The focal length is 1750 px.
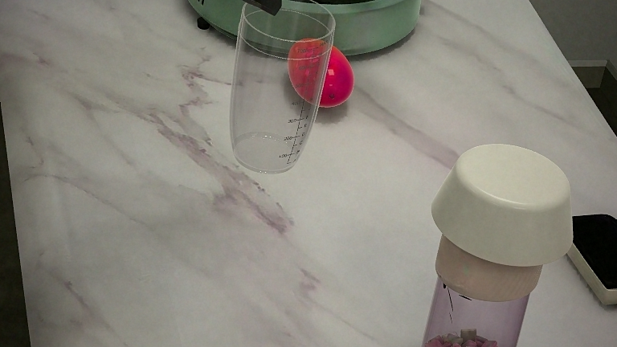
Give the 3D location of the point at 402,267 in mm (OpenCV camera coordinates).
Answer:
(88, 88, 1636)

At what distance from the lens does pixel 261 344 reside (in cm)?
151.3

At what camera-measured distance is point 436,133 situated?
1.845m

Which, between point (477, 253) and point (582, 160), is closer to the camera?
point (477, 253)

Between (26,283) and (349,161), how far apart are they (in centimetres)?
37.4

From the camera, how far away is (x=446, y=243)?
1.433 metres

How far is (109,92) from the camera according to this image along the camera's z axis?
1820 millimetres

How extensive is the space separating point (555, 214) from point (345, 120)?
491mm

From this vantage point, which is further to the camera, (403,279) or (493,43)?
(493,43)

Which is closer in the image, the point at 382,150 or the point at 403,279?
the point at 403,279

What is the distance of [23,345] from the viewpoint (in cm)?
256.0

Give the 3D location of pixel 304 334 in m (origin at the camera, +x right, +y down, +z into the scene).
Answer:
(-0.003, 0.141, 1.533)

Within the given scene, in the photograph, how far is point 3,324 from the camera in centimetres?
259.3

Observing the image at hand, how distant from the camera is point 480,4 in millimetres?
2107

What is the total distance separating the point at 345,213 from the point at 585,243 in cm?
23.2

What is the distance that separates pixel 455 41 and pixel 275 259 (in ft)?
1.662

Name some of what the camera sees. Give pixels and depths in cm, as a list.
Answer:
- white bowl (491, 201): 137.4 cm
- measuring cup (258, 132): 161.2 cm

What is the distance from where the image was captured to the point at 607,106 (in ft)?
11.129
